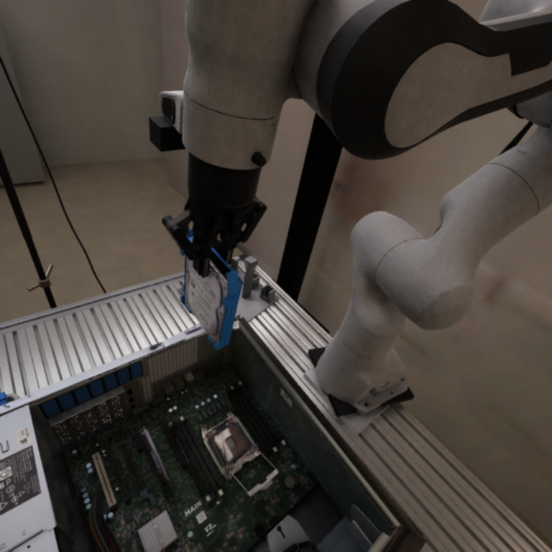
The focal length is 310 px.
[request] Find the depth of the blue drive caddy at pixel (218,300). I need it in m.
[reply] approximately 0.424 m
[request] Quick check: how far is pixel (431,438) from the blue drive caddy at pixel (218,300) in m?
[reply] approximately 0.595 m
[request] Is pixel (431,438) more than 0.9 m from where the picture was taken?
[reply] nope
[request] How far is pixel (322,136) from pixel (473,277) in m?
[reply] approximately 1.024 m
[request] Does the camera see pixel (322,136) from a shorter distance than pixel (473,277)?
[reply] nope
